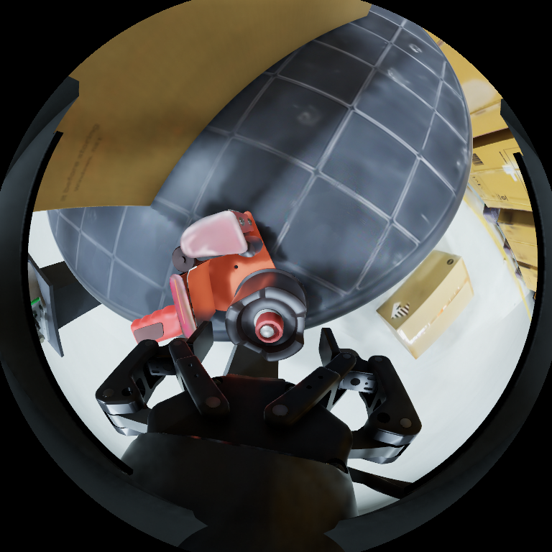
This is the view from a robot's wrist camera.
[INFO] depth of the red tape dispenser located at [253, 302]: 17.0 centimeters
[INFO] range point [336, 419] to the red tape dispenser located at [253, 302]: 12.1 centimeters
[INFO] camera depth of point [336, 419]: 6.2 centimeters
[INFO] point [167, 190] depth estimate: 19.4 centimeters
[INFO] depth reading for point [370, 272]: 21.1 centimeters
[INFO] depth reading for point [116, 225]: 20.6 centimeters
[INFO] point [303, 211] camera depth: 19.7 centimeters
